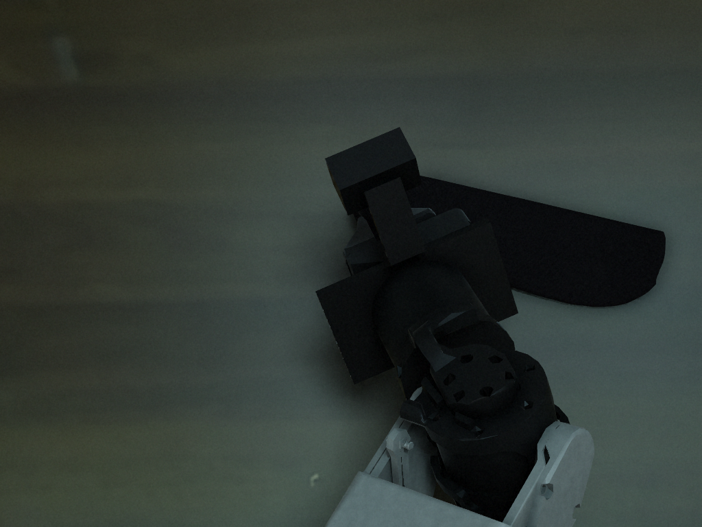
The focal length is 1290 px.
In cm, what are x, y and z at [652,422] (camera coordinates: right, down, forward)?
(18.6, 9.8, 79.6)

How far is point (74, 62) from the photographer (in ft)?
2.803

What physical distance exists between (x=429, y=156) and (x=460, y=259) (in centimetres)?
14.3

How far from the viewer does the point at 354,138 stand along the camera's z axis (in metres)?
0.838

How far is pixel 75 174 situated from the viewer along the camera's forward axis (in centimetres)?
84.0

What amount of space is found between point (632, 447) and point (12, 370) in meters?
0.390

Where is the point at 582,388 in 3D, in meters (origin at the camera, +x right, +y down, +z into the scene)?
(0.143, 0.078, 0.801)

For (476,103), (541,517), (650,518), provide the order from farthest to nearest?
1. (476,103)
2. (650,518)
3. (541,517)

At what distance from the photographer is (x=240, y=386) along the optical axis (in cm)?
80.9

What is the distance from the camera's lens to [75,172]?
2.755 feet

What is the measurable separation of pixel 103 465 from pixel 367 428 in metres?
0.166

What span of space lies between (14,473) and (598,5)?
1.575 feet

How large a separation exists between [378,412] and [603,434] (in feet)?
0.458

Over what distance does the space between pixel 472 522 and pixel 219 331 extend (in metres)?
0.297

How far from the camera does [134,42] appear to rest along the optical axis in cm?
85.6

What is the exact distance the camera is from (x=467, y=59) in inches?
33.28

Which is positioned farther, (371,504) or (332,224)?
(332,224)

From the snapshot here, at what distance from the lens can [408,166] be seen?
0.658 meters

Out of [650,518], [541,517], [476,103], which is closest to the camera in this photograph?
[541,517]

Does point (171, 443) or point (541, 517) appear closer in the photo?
point (541, 517)

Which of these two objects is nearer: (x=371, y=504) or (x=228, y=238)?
(x=371, y=504)

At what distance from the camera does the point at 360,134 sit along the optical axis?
0.838 m

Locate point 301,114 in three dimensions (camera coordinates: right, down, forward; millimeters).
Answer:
(-32, -97, 842)
